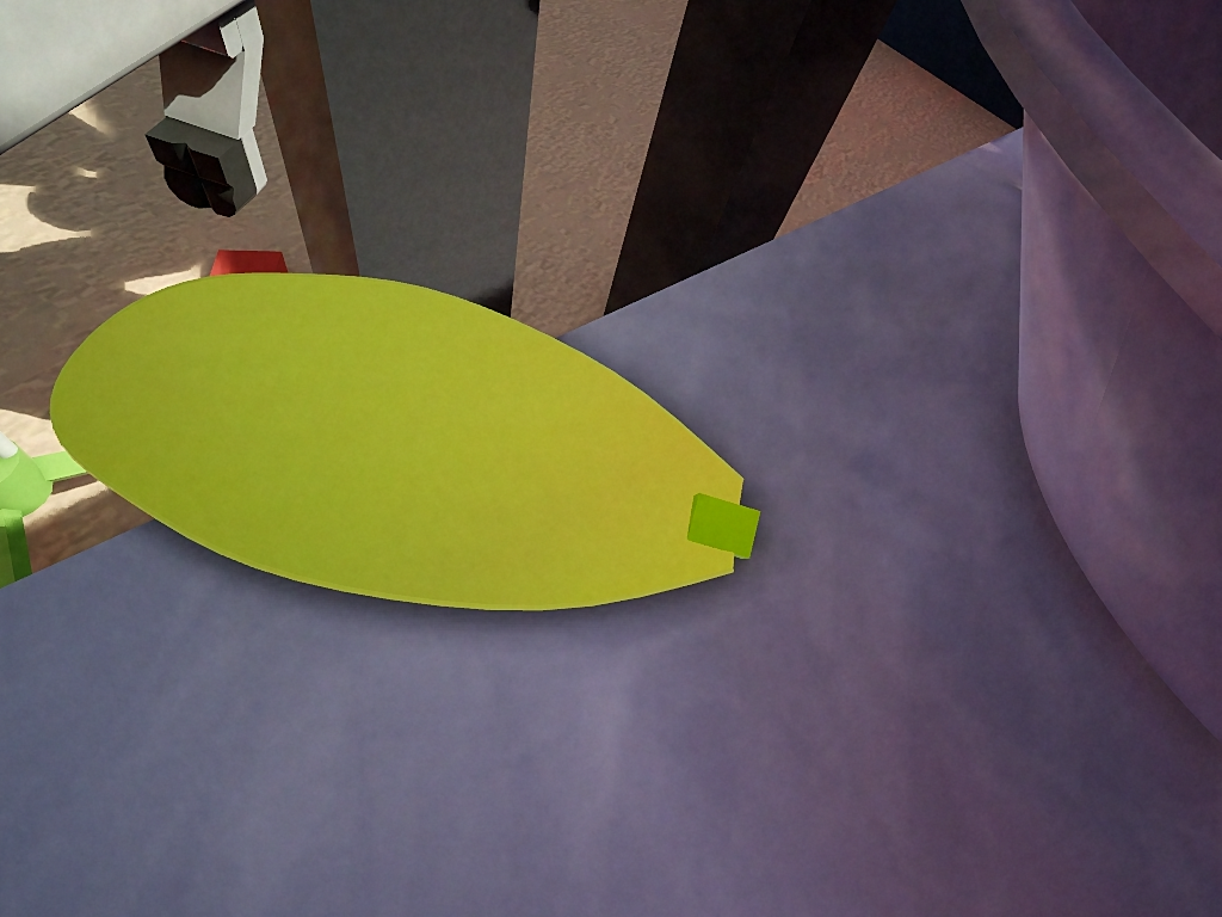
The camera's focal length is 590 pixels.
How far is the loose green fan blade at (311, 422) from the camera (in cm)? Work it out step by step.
Actual span ≈ 17.0 cm
Opposite edges: (63, 366), (757, 524)
Span in pixels = √((757 - 63)² + (524 - 366)²) = 712 px
Depth = focal length × actual span / span in pixels = 590 × 17.0 / 712 = 14.1 cm
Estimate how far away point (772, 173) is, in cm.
68.6
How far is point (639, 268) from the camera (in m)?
0.847
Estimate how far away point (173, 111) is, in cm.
14.3
